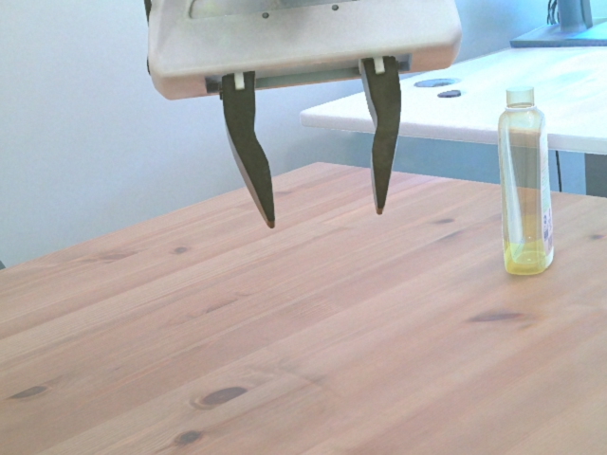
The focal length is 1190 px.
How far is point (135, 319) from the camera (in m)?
0.947
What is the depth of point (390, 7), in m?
0.763
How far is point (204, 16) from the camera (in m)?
0.767
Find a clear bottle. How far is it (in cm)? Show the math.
Location: (520, 169)
Edges: (520, 86), (529, 274)
Size in the image = sqrt((529 - 520)^2 + (274 - 86)^2) = 188 px
Physical size: about 14.8 cm
Distance from the camera = focal length * physical size / size in the image = 1190 * 14.8 / 188 = 93.7 cm
